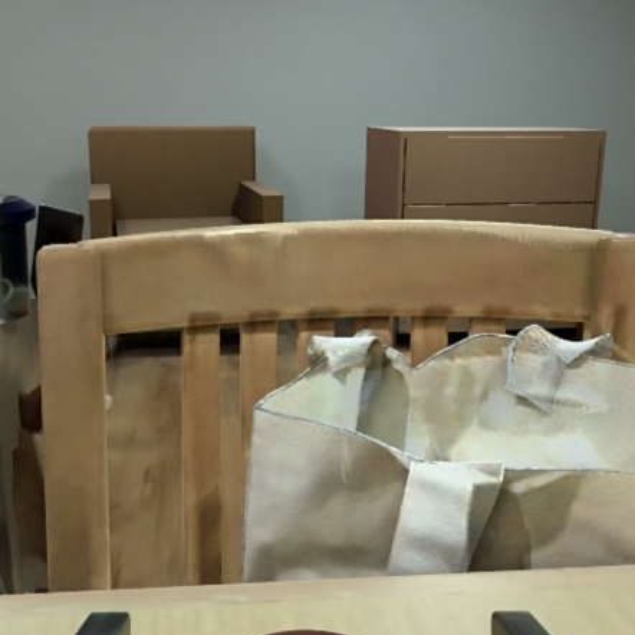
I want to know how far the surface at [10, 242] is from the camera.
Approximately 145.9cm.
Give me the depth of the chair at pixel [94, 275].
Approximately 58.6cm.
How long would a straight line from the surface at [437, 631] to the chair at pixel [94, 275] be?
Approximately 36.8cm.
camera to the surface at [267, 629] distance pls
Approximately 31.9cm.
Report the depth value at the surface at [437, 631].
Approximately 32.2cm.
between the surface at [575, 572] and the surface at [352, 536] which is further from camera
The surface at [352, 536].
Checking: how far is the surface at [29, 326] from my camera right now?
Approximately 170.1cm.
